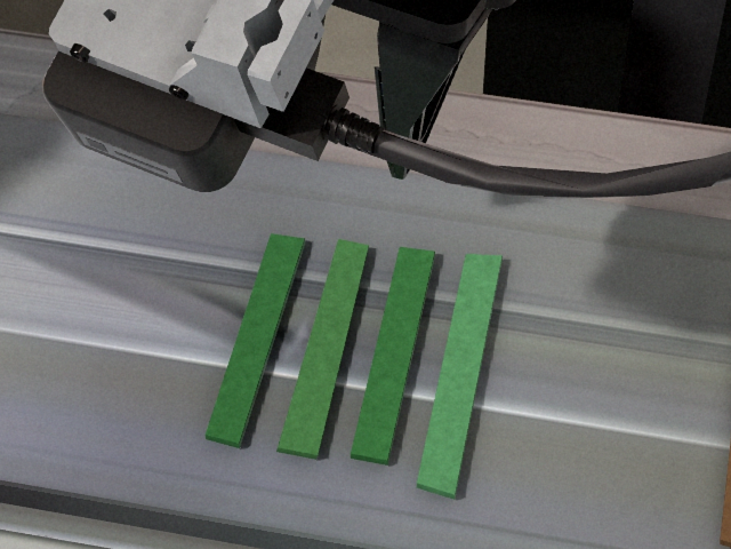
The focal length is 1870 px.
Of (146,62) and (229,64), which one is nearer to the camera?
(229,64)

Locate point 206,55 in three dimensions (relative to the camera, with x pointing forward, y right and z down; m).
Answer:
(0.362, -0.031, -0.042)

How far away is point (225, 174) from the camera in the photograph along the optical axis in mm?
405

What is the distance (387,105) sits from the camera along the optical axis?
467 millimetres

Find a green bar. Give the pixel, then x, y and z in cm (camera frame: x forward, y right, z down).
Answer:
[476, 278], at (57.2, 3.4, 0.1)

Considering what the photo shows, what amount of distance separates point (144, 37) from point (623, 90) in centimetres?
56.1

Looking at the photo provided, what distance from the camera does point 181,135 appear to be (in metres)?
0.391

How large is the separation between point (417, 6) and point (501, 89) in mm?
1081

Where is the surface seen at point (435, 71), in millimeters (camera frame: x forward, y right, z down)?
(439, 17, -48)

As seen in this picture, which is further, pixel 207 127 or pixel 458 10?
pixel 458 10

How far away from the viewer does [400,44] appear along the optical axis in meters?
0.435

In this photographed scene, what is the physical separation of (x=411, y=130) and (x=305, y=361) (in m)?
0.103

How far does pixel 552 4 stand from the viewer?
1.420 m

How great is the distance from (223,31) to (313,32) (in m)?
0.019

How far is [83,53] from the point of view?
0.392 metres

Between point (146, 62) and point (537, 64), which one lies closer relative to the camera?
point (146, 62)

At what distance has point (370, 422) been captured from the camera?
1.775 ft

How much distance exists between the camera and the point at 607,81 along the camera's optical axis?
1472 mm
